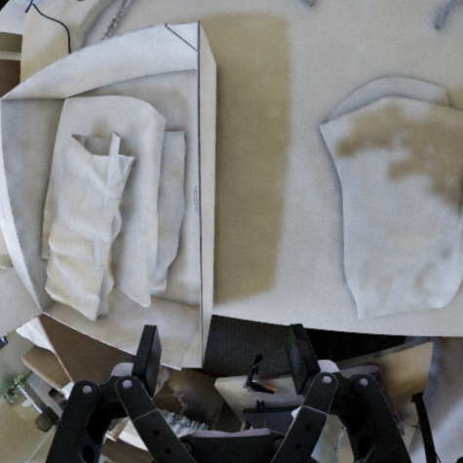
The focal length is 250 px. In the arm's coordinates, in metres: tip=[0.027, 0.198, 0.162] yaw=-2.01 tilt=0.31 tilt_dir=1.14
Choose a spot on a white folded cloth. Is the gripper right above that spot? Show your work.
White folded cloth: at (399, 135)
Where the gripper would land: (264, 221)
Error right in the image ≈ 0.165 m
Error up in the image ≈ 0.142 m
Image right, in the arm's axes = (cos(yaw), sin(yaw)) = (cos(-2.01), sin(-2.01)) = (-0.425, -0.905)
Image up, in the arm's axes = (-sin(yaw), cos(yaw)) = (0.905, -0.425)
Move = error right × image right + error up × image up = 0.165 × (-0.425, -0.905) + 0.142 × (0.905, -0.425) = (0.058, -0.210) m
Goal = tip + move = (0.027, 0.198) + (0.058, -0.210) = (0.085, -0.012) m
Length of the move = √(0.058² + (-0.210)²) = 0.218 m
Lined up (within 0.02 m)? 0.218 ≥ 0.02, so no
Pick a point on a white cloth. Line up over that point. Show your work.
White cloth: at (78, 246)
Where the gripper would land: (264, 221)
Error right in the image ≈ -0.246 m
Error up in the image ≈ -0.025 m
Image right, in the arm's axes = (cos(yaw), sin(yaw)) = (cos(-2.01), sin(-2.01)) = (-0.425, -0.905)
Image up, in the arm's axes = (-sin(yaw), cos(yaw)) = (0.905, -0.425)
Move = error right × image right + error up × image up = -0.246 × (-0.425, -0.905) + (-0.025) × (0.905, -0.425) = (0.082, 0.233) m
Goal = tip + move = (0.027, 0.198) + (0.082, 0.233) = (0.109, 0.431) m
Length of the move = √(0.082² + 0.233²) = 0.247 m
Lined up already (within 0.02 m)? 0.247 ≥ 0.02, so no
